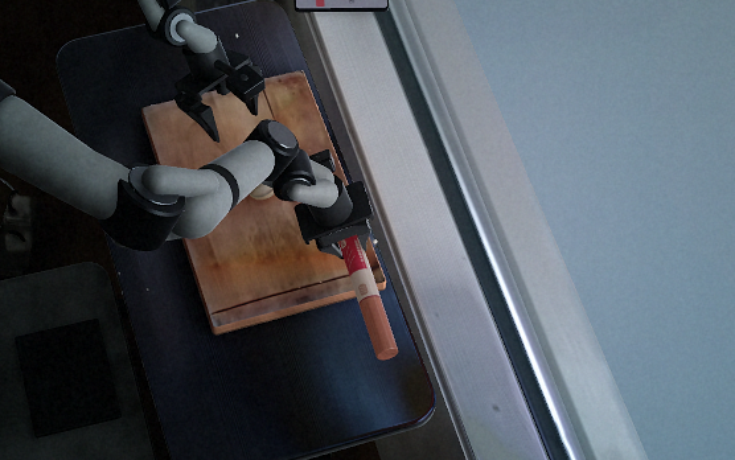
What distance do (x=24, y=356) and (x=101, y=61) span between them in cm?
58.1

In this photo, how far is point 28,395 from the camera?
2758 millimetres

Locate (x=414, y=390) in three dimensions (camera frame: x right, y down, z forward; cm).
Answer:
(6.6, 22.7, 226.6)

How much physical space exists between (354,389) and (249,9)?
0.700m

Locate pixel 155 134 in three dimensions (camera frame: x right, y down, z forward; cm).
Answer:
(-32.3, -14.6, 244.1)

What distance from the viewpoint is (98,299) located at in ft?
9.431

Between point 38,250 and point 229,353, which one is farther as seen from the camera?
point 38,250

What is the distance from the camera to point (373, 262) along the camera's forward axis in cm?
234.5

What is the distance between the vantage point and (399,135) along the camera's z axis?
2.497 meters

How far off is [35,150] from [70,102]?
0.722m

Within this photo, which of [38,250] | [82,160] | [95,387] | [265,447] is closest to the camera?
[82,160]

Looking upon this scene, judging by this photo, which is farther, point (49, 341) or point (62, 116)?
point (62, 116)

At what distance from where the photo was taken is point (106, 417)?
274.6 cm

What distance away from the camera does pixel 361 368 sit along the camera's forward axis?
228.0cm

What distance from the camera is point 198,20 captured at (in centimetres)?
259.0

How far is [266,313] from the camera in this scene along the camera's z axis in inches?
90.18

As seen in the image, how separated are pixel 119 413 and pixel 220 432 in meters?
0.582
